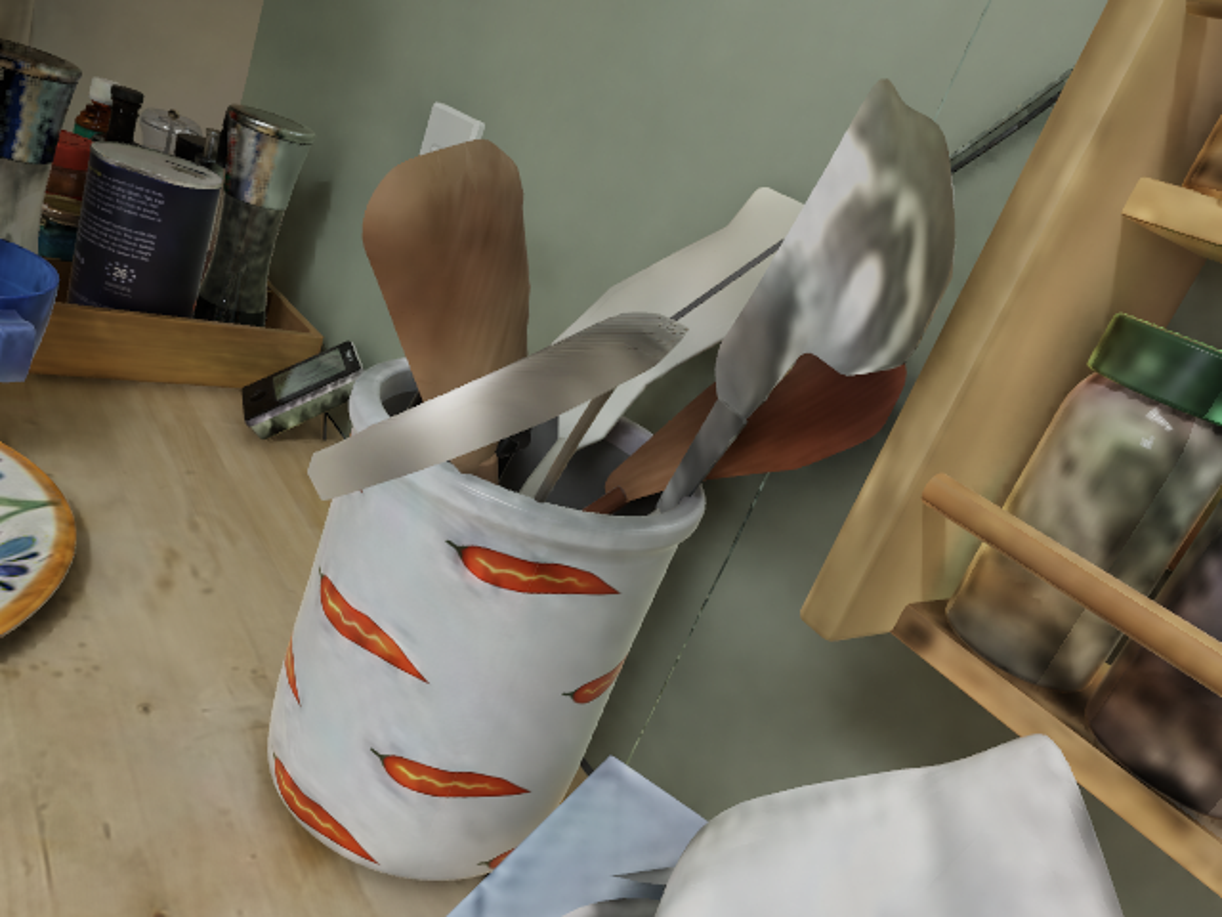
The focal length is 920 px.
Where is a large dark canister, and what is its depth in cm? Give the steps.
Position in the image: (146, 253)
Opposite edges: (133, 311), (158, 151)
Size in the image = √((158 − 133)² + (311 − 151)²) = 162 px
True size ≈ 12.4 cm
Distance from the camera = focal length × true size / size in the image = 920 × 12.4 / 162 = 70.4 cm
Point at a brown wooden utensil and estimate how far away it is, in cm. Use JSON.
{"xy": [461, 220], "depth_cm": 23.4}
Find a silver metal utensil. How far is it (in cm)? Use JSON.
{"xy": [476, 423], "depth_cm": 14.5}
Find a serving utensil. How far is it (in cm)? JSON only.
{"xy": [873, 287], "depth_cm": 25.7}
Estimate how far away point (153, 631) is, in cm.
44.6
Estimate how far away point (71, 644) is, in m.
0.419
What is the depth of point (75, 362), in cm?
64.1
